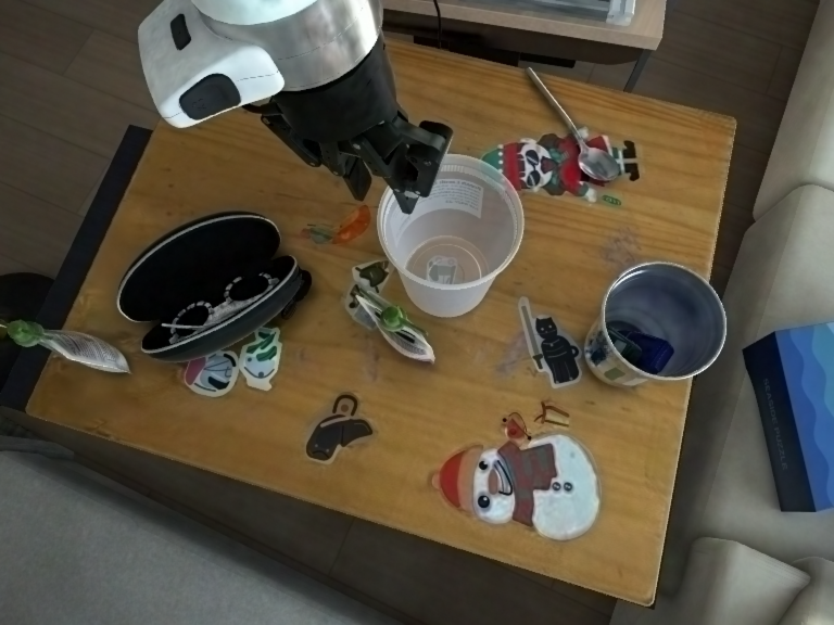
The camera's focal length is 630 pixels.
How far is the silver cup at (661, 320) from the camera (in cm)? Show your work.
True size ≈ 11.2 cm
Edges: (588, 332), (724, 311)
Size in pixels = sqrt((724 - 588)^2 + (332 - 311)^2) = 138 px
Distance = focal length * true size / size in pixels = 630 * 11.2 / 138 = 51.1 cm
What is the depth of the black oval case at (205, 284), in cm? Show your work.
True size ≈ 15.0 cm
Edges: (130, 319), (274, 253)
Size in pixels = sqrt((274 - 130)^2 + (319 - 253)^2) = 158 px
Distance = focal length * true size / size in pixels = 630 * 15.0 / 158 = 59.8 cm
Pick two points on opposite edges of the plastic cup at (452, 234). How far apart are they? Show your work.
True size ≈ 11.4 cm
Edges: (395, 266), (519, 199)
Size in pixels = sqrt((519 - 395)^2 + (266 - 199)^2) = 141 px
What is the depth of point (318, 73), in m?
0.32
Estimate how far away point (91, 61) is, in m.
1.84
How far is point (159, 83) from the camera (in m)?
0.32
